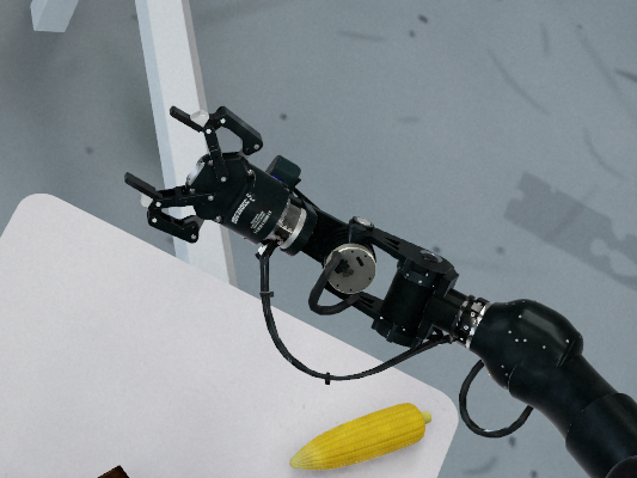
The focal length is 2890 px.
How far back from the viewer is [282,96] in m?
4.647

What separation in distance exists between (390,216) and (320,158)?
0.145m

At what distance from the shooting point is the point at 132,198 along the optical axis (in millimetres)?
4450

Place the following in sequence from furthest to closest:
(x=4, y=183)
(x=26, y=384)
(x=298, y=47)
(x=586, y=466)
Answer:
(x=298, y=47) > (x=4, y=183) > (x=26, y=384) > (x=586, y=466)

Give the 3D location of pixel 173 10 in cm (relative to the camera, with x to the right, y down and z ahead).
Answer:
(-20.0, -31.7, 400.9)

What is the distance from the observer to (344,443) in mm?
3388

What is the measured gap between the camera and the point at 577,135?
4805mm

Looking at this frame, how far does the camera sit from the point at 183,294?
11.420 ft

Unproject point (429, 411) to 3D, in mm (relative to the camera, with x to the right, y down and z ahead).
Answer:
(135, 210, 3509)

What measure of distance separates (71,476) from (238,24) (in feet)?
5.016

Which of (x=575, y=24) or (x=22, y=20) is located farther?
(x=575, y=24)

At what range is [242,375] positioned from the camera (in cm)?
344.8

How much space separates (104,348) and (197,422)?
141 mm

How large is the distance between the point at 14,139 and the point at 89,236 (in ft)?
3.235

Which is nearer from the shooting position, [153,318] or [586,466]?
[586,466]

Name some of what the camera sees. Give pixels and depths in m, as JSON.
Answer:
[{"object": "yellow corn", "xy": [323, 454], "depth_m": 3.379}]

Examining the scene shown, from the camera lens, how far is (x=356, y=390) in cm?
349.1

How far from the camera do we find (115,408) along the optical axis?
3.369m
